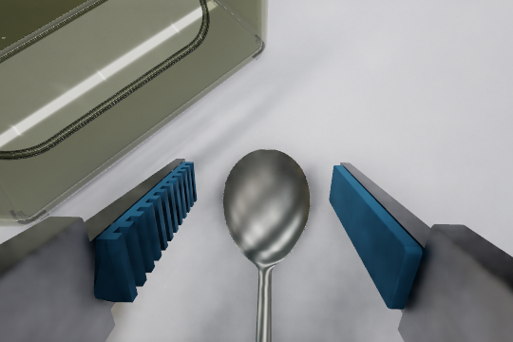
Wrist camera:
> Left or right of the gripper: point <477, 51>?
right
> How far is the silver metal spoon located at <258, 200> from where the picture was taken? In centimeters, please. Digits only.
10.1
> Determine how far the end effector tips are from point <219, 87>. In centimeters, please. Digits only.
6.5
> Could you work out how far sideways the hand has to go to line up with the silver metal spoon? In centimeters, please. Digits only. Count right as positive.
-0.2
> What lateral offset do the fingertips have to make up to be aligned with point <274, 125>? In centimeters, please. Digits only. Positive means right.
0.5
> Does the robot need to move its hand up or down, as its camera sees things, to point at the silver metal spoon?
down
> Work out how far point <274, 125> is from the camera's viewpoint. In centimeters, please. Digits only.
11.7
